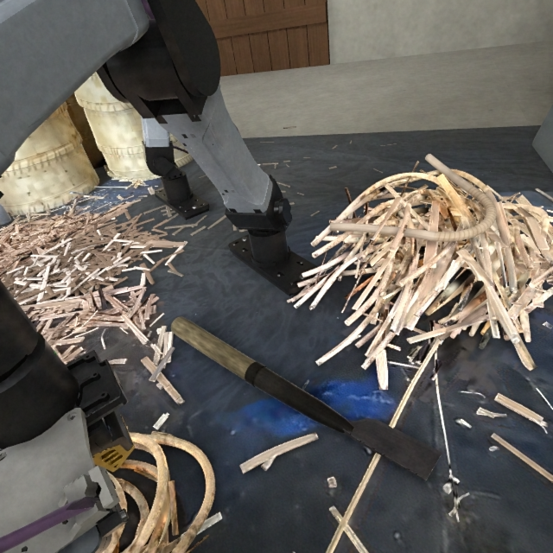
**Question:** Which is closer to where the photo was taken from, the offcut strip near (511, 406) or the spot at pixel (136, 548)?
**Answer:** It's the spot at pixel (136, 548).

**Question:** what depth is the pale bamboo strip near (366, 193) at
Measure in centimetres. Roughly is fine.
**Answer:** Estimated at 50 centimeters.

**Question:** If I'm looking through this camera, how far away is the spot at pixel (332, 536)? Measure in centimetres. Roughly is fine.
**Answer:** 31 centimeters.

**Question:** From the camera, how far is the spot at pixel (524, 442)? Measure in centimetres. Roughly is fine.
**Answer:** 35 centimeters.

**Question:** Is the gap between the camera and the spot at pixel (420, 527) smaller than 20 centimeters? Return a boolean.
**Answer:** False

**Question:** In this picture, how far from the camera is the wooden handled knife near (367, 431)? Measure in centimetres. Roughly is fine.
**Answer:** Approximately 37 centimeters.

